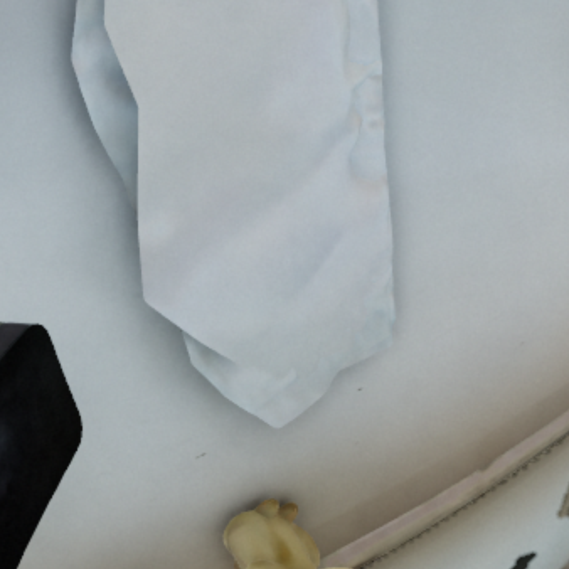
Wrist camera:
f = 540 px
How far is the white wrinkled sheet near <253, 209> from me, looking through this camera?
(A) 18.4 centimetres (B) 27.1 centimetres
(A)
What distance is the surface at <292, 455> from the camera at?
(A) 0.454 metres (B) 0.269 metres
(B)
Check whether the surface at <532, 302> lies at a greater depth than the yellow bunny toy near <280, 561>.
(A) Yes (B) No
(A)
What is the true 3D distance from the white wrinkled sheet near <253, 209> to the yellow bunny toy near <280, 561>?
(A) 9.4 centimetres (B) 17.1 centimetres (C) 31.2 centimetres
(B)
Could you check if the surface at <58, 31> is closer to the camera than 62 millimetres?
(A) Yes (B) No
(B)
